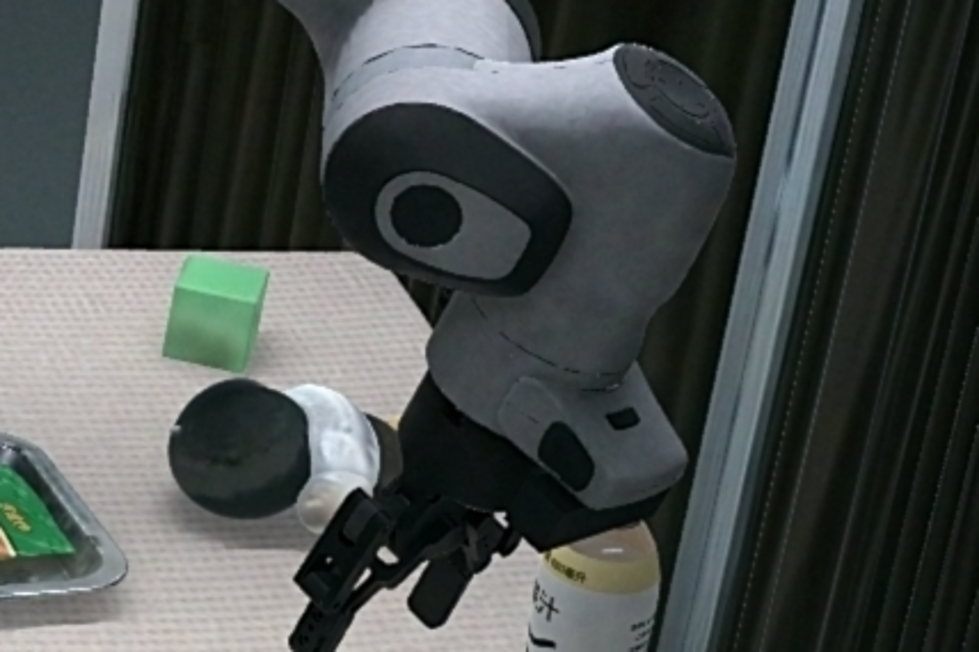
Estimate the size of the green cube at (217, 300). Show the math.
Actual size ≈ 7.0 cm
Opposite edges: (203, 365), (226, 261)
Size in the image = √((226 − 203)² + (365 − 261)²) = 107 px
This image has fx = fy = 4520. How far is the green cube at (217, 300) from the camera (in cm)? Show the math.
Distance = focal length × actual size / size in the image = 4520 × 7.0 / 107 = 295.7 cm
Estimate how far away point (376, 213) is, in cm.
200.4
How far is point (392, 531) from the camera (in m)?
2.142
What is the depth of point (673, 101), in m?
2.005
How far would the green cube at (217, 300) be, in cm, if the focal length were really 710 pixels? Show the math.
Distance = focal length × actual size / size in the image = 710 × 7.0 / 107 = 46.4 cm
